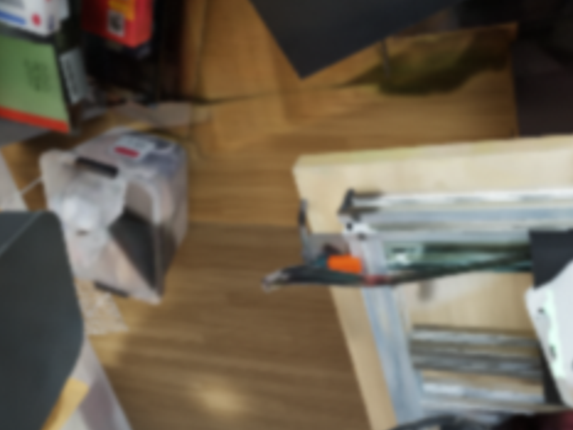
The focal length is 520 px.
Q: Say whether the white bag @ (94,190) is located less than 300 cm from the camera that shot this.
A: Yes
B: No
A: A: Yes
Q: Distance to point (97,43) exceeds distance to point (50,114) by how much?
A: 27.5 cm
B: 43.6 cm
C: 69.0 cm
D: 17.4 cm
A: D: 17.4 cm
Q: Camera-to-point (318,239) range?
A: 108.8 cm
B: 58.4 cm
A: B: 58.4 cm
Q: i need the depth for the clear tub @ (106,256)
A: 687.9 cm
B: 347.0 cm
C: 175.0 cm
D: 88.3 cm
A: C: 175.0 cm
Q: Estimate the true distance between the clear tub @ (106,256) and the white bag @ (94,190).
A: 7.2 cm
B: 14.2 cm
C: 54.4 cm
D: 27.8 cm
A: D: 27.8 cm
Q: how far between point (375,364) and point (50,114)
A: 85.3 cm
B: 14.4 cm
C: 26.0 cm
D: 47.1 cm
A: A: 85.3 cm
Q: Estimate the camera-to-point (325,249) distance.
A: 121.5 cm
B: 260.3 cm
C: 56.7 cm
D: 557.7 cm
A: C: 56.7 cm
